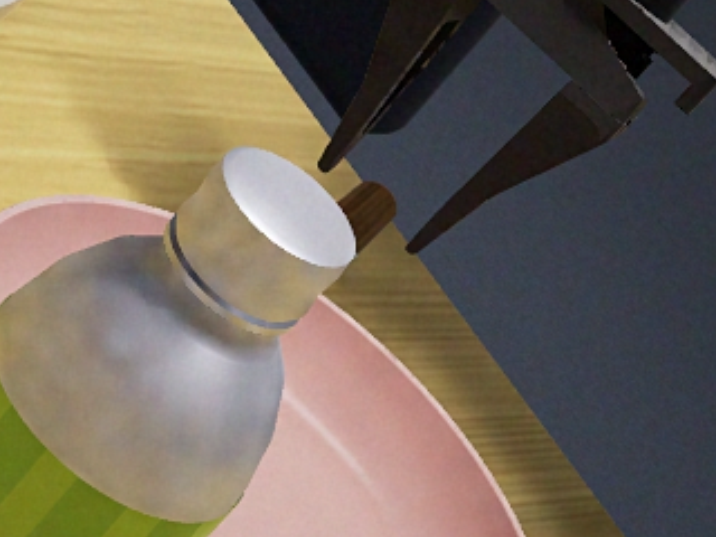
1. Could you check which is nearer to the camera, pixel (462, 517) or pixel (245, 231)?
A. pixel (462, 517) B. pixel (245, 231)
B. pixel (245, 231)
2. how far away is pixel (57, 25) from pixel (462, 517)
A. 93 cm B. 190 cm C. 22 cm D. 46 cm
C. 22 cm
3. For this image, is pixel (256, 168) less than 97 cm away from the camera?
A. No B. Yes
B. Yes
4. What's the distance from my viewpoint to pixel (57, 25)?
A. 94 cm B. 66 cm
A. 94 cm
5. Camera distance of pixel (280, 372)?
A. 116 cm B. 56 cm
B. 56 cm
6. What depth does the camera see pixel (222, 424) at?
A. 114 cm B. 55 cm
B. 55 cm
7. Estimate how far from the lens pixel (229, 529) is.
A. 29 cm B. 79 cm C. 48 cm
B. 79 cm
